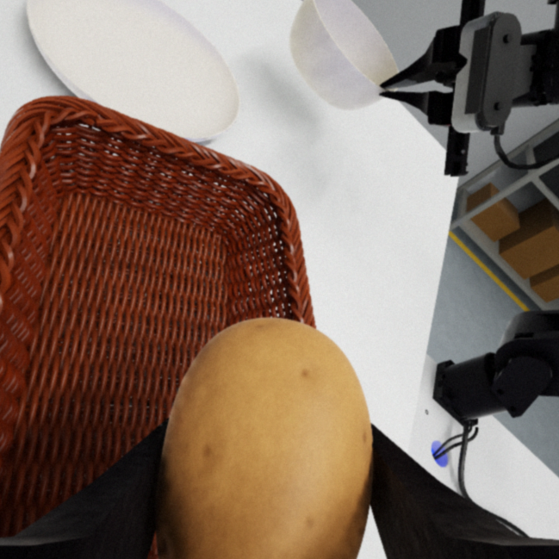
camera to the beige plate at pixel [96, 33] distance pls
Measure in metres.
0.400 m.
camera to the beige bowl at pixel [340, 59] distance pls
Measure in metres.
0.415 m.
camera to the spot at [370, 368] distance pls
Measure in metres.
0.418 m.
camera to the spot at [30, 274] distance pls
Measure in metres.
0.235 m.
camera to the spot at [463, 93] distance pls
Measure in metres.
0.323 m.
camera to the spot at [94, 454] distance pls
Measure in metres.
0.234 m.
